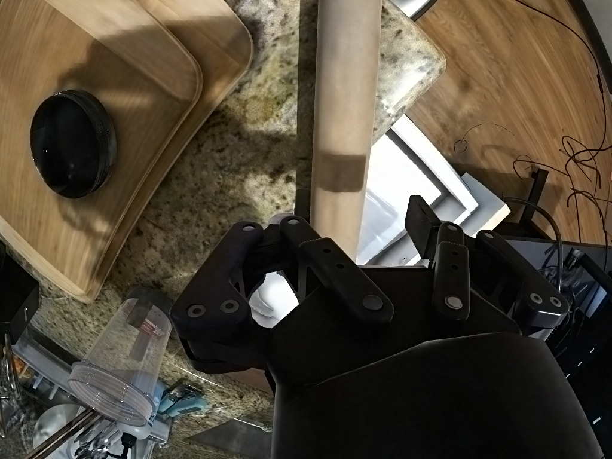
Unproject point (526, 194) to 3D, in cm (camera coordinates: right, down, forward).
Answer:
(112.5, -17.8, 116.9)

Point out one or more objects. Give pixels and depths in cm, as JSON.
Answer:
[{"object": "teal can opener", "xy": [187, 403], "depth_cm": 42.8}, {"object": "clear plastic cup", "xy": [119, 396], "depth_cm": 19.7}, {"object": "silver metal utensil", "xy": [9, 364], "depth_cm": 22.8}]

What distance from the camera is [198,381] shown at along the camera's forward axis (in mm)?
449

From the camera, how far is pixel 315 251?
0.095m

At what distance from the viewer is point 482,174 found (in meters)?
1.127

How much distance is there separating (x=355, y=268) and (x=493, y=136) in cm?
131.2

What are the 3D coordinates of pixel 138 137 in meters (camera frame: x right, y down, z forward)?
(-0.138, -0.076, 0.202)

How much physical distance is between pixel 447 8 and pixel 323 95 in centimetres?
108.7

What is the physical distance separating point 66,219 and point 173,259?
13.6 cm

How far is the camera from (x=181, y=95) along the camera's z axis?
18.7 centimetres

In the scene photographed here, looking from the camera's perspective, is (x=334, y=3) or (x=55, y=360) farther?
(x=55, y=360)

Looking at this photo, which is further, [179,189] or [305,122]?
[179,189]

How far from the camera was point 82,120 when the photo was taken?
18.6cm

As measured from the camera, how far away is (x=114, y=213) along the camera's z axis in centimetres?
23.7

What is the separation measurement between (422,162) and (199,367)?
37.9cm

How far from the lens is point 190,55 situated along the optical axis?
181mm

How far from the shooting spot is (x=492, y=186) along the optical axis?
1.156 metres

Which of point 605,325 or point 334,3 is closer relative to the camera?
point 334,3
